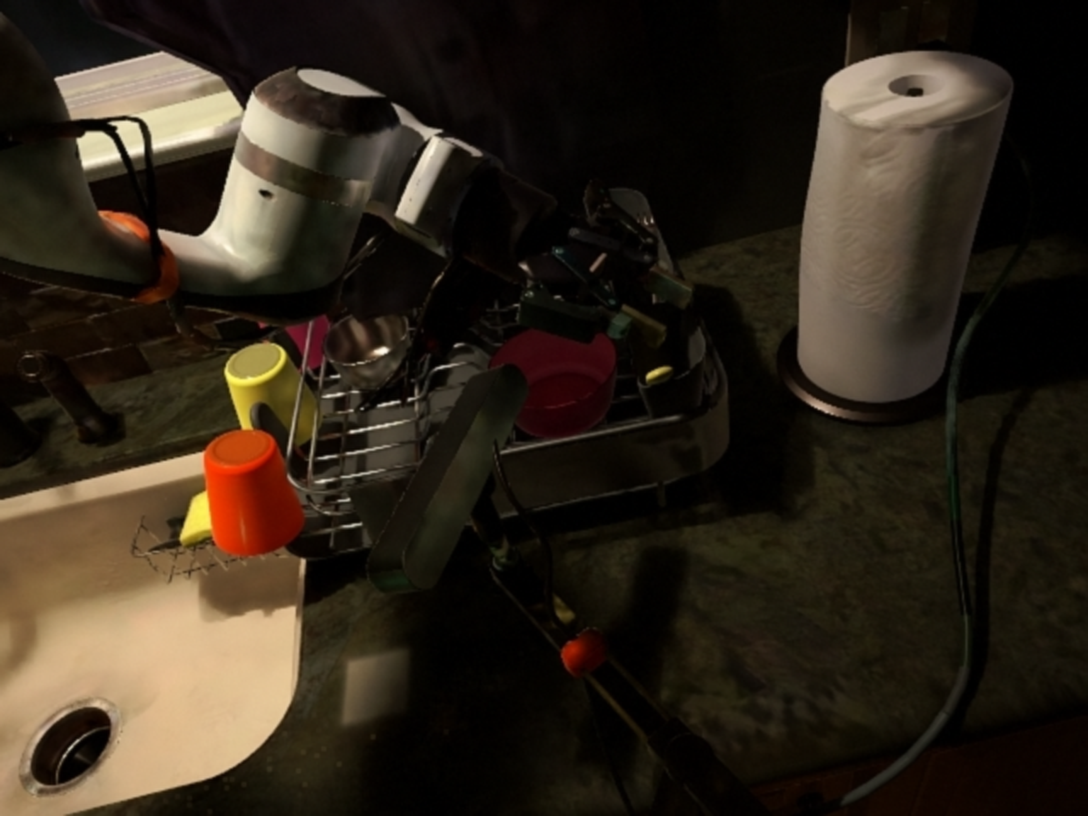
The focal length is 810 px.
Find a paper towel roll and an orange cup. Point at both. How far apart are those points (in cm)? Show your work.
Paper towel roll: pixel (934, 181), depth ~ 59.1 cm
Orange cup: pixel (238, 500), depth ~ 64.5 cm
Gap across the image ~ 57.8 cm
Depth gap = 64.5 - 59.1 = 5.4 cm
Straight-line distance = sqrt(gap across the image**2 + depth gap**2) = sqrt(57.8**2 + 5.4**2) = 58.1 cm
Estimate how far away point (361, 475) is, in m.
0.743
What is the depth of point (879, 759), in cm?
55.5
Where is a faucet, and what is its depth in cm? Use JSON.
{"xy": [60, 379], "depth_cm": 88.6}
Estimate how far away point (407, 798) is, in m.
0.574
